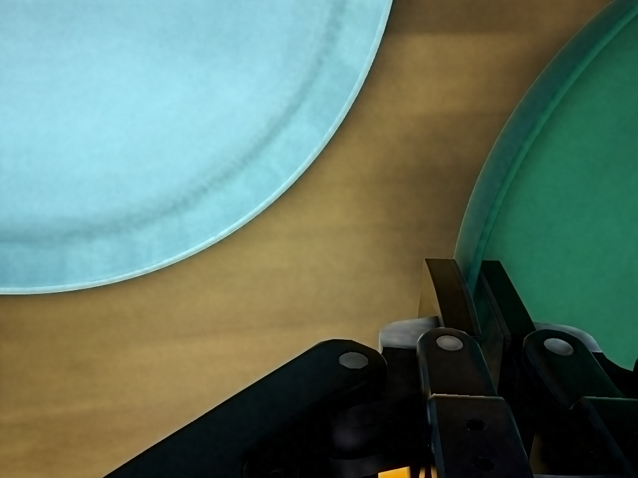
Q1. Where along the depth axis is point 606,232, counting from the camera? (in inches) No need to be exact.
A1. ~7 inches

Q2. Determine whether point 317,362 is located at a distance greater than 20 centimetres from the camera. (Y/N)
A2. N

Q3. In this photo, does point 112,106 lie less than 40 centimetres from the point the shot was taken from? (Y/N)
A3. Y

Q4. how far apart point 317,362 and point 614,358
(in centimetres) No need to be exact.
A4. ~12 centimetres

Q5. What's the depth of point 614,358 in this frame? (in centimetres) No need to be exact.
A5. ~21 centimetres

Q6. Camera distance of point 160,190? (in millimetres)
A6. ~203 millimetres

